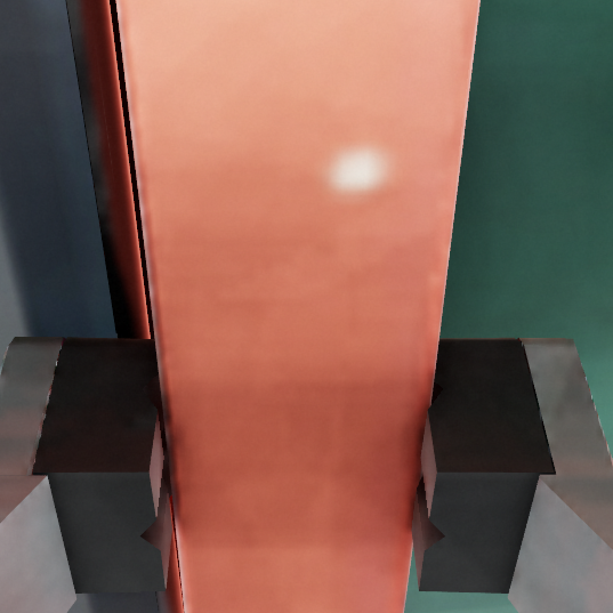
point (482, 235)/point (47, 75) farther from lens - Point (482, 235)
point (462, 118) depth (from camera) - 6.8cm
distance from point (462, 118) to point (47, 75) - 3.3cm
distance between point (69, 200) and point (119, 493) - 2.5cm
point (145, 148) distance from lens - 6.9cm
